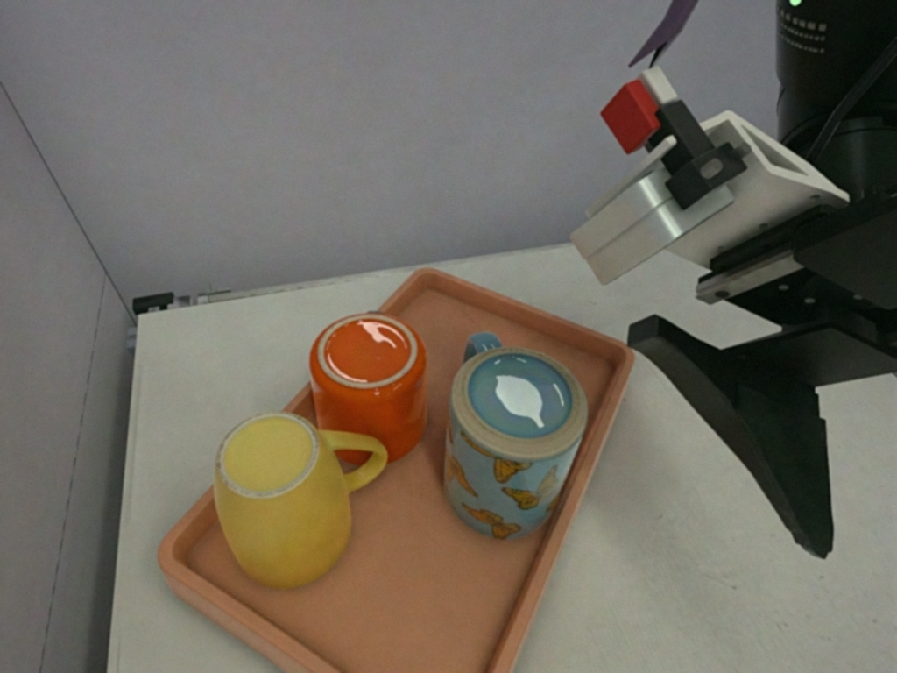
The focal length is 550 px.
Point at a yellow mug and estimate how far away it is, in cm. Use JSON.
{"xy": [289, 495], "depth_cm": 29.6}
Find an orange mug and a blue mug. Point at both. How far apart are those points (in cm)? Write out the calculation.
Orange mug: pixel (368, 385), depth ~ 36.7 cm
Blue mug: pixel (536, 401), depth ~ 33.4 cm
Gap in the image plane ~ 10.8 cm
Depth gap = 36.7 - 33.4 = 3.3 cm
Total distance = sqrt(gap in the image plane**2 + depth gap**2) = sqrt(10.8**2 + 3.3**2) = 11.3 cm
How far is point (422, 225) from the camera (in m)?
0.654
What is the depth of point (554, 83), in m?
0.574
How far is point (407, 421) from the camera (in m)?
0.401
